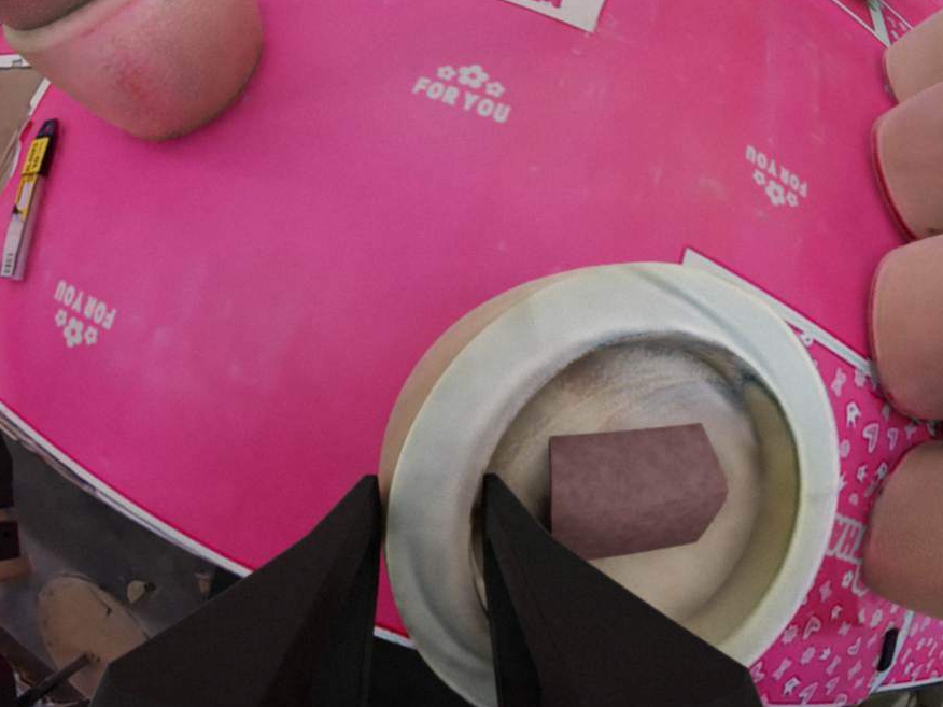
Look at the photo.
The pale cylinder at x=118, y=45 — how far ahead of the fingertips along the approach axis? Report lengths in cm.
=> 12.0
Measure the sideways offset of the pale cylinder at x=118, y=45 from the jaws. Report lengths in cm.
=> 14.8 to the left
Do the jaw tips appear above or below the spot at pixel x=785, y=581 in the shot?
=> above
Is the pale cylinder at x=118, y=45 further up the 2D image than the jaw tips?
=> yes
